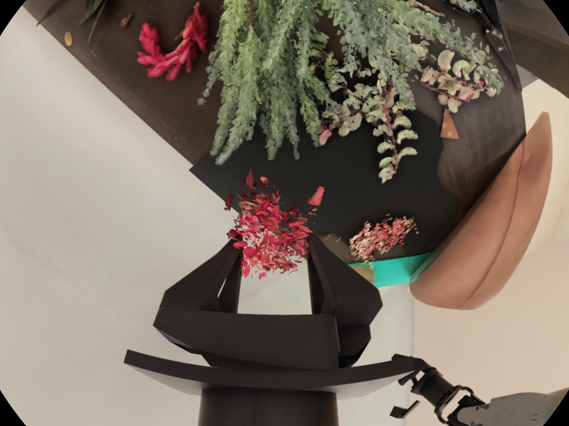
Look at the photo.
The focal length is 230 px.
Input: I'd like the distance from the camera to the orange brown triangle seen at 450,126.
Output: 208 mm
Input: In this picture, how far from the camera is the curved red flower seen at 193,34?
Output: 178 mm
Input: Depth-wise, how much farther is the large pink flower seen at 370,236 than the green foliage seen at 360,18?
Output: 277 mm
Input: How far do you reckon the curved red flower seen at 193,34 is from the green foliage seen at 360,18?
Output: 187 mm
